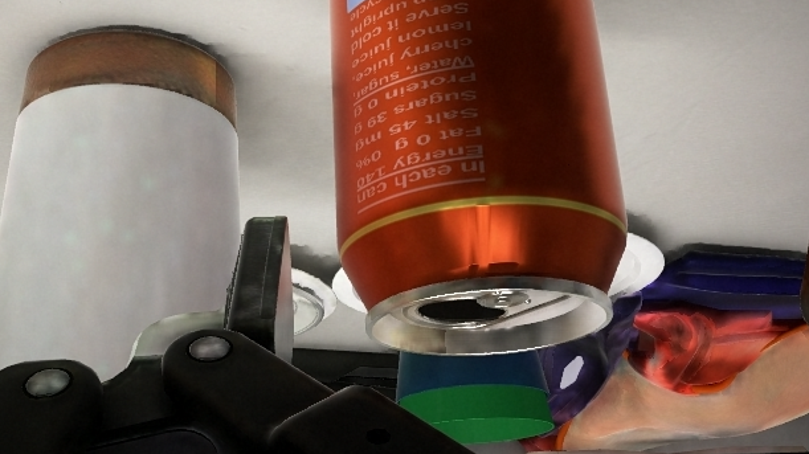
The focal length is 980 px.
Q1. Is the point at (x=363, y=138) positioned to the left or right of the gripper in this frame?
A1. left

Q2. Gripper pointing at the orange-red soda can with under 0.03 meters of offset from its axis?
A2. Yes.

